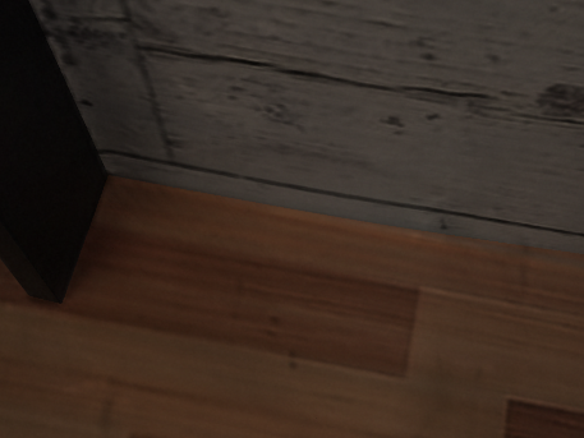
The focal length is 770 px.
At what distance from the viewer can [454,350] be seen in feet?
0.730

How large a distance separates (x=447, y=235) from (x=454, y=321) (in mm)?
29

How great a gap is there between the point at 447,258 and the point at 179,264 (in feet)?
0.272

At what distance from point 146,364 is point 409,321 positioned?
78mm

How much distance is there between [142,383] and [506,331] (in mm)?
108

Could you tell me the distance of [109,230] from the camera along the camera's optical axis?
246 millimetres

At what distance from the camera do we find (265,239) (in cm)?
24.3

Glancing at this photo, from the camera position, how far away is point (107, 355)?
22.6 cm

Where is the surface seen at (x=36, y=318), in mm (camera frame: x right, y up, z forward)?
(-74, -30, 232)

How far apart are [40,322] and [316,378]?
8.2 cm

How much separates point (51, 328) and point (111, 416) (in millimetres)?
33

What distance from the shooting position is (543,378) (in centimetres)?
21.7

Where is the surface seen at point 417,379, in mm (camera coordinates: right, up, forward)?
(37, -47, 219)

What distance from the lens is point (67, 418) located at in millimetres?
217

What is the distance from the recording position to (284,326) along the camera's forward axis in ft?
0.749

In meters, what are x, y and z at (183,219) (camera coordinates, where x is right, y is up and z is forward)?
(-0.033, -0.001, 0.247)

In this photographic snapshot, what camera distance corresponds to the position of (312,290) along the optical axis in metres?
0.234

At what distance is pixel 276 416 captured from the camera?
21.5cm
